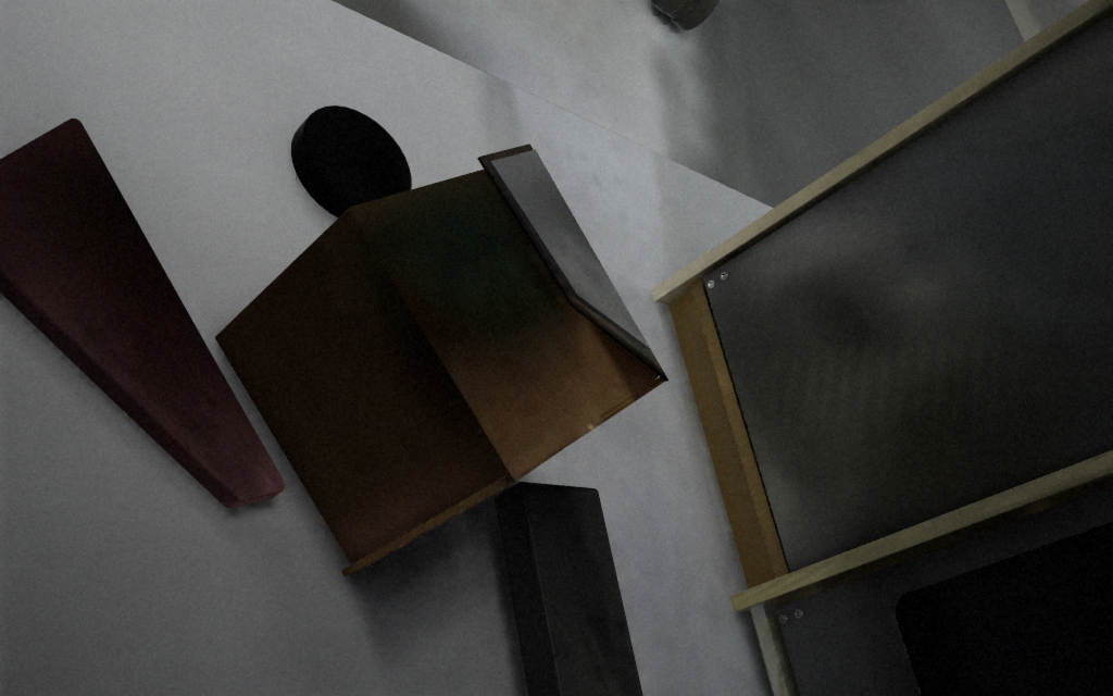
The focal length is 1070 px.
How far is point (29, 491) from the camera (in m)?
0.489
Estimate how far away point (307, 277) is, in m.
0.538
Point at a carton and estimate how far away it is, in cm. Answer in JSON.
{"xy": [414, 302], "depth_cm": 51.0}
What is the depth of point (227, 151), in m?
0.662
